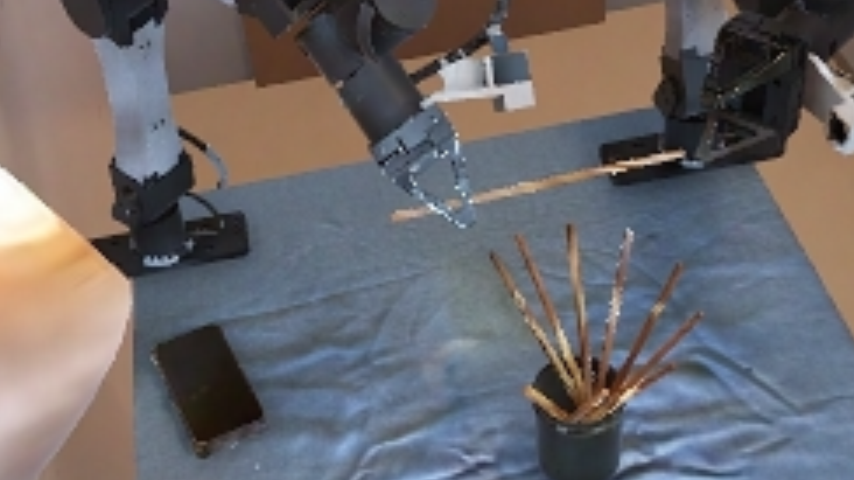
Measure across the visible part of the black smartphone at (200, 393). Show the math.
True size: about 7.8 cm
Opposite edges: (175, 405), (244, 373)
Size in the image = sqrt((244 - 175)^2 + (405 - 373)^2) = 76 px
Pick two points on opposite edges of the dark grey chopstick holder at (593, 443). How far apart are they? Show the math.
True size: about 7.7 cm
Opposite edges: (535, 446), (623, 446)
Size in the image = 623 - 535 = 88 px
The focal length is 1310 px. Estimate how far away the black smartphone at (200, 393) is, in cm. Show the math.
Distance = focal length * true size / size in the image = 1310 * 7.8 / 76 = 134.4 cm
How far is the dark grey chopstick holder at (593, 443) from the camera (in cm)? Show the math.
Distance = focal length * true size / size in the image = 1310 * 7.7 / 88 = 114.6 cm
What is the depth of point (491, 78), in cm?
103.6
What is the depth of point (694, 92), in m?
1.39
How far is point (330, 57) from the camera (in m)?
1.03
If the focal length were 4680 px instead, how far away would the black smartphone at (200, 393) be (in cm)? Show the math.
Distance = focal length * true size / size in the image = 4680 * 7.8 / 76 = 480.3 cm
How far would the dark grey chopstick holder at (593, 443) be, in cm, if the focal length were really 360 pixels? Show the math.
Distance = focal length * true size / size in the image = 360 * 7.7 / 88 = 31.5 cm
